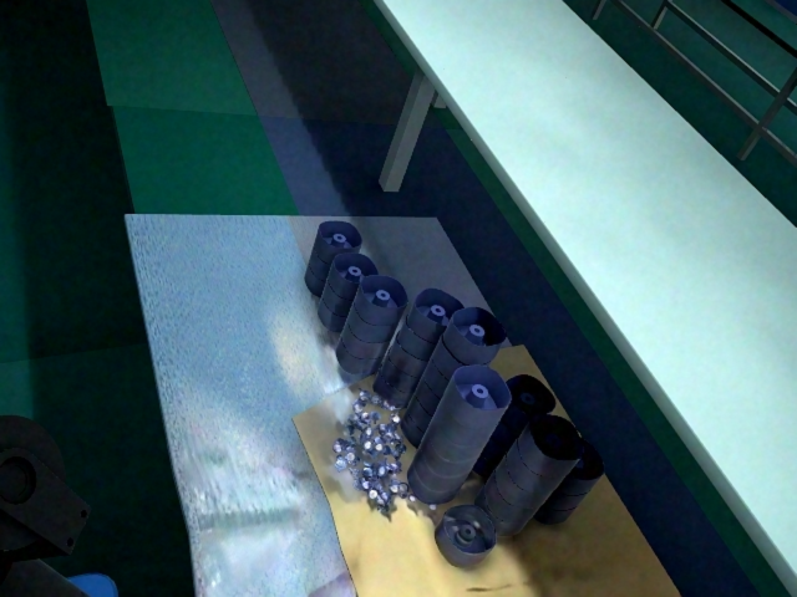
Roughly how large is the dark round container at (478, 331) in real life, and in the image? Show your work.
Real size ≈ 8.8 cm
Opposite edges: (448, 323), (500, 349)
Size in the image = √((500 − 448)² + (349 − 323)²) = 58 px
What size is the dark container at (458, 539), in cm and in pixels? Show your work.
Real size ≈ 9.1 cm
Opposite edges: (451, 507), (479, 563)
Size in the image = √((479 − 451)² + (563 − 507)²) = 63 px
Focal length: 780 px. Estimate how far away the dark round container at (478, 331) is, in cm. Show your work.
Distance = focal length × real size ÷ size in the image = 780 × 8.8 ÷ 58 = 118.3 cm
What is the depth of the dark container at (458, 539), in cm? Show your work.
Distance = focal length × real size ÷ size in the image = 780 × 9.1 ÷ 63 = 112.7 cm
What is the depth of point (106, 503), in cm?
188.3
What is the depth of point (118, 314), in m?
2.326
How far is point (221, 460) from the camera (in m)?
1.192
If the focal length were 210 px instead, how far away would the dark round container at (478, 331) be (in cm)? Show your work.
Distance = focal length × real size ÷ size in the image = 210 × 8.8 ÷ 58 = 31.9 cm
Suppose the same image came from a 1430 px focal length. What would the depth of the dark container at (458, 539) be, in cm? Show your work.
Distance = focal length × real size ÷ size in the image = 1430 × 9.1 ÷ 63 = 206.6 cm
